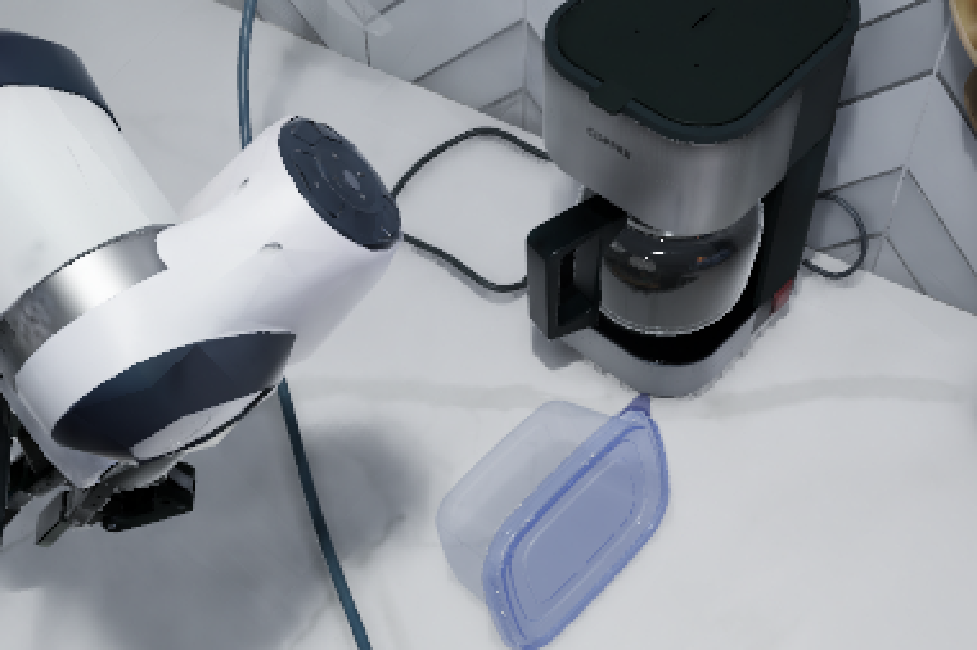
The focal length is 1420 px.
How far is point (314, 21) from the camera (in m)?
1.173
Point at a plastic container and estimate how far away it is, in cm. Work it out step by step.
Location: (584, 491)
Edge pixels: (491, 617), (665, 443)
Span in the image = sqrt((665 - 491)^2 + (617 - 443)^2) = 246 px
Actual span: about 15.8 cm
Depth = focal length * actual span / span in the image = 1420 * 15.8 / 246 = 91.2 cm
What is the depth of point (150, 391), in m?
0.551
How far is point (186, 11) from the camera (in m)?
1.216
